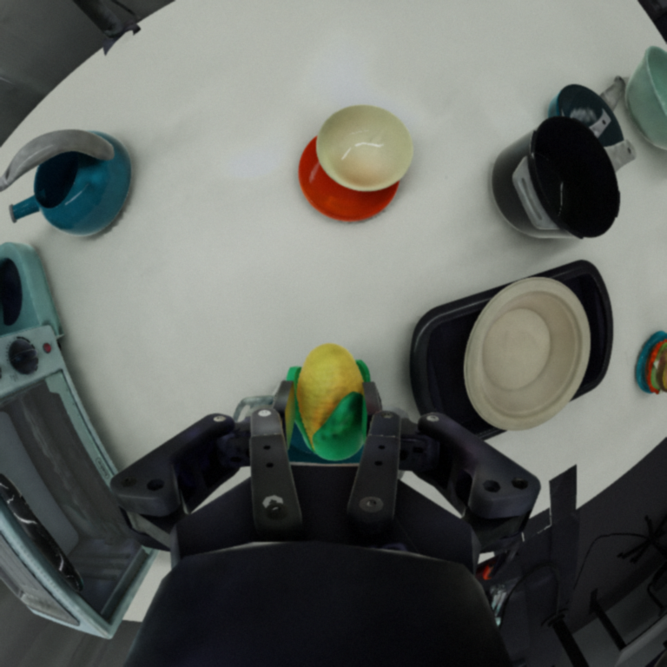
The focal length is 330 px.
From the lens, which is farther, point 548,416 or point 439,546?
point 548,416

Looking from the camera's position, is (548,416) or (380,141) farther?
(548,416)

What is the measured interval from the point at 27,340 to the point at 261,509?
35.5 cm

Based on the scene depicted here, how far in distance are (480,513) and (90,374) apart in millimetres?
422

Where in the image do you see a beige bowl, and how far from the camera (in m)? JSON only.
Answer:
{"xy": [536, 366], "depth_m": 0.319}

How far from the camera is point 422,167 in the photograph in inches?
11.21

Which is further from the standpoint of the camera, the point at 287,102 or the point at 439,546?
the point at 287,102

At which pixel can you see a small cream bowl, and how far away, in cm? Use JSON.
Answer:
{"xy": [378, 143], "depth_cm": 26.9}

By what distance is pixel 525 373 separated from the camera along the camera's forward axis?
0.321 meters

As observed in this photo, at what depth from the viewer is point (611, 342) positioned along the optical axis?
0.286 m

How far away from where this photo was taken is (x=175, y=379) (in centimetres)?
32.7

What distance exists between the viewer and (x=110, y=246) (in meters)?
0.298

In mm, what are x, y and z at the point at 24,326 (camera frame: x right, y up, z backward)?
(-372, 8, -272)

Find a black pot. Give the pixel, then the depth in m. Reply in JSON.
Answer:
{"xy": [563, 180], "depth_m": 0.276}

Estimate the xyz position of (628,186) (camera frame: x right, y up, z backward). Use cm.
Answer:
(38.8, 19.4, -27.8)

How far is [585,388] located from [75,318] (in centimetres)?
60.6

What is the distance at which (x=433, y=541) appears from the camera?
0.068 meters

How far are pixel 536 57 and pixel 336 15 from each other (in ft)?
0.816

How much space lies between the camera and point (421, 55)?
0.845 ft

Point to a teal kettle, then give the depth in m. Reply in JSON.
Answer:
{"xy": [71, 170], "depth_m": 0.275}

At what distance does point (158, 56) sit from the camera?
9.96 inches
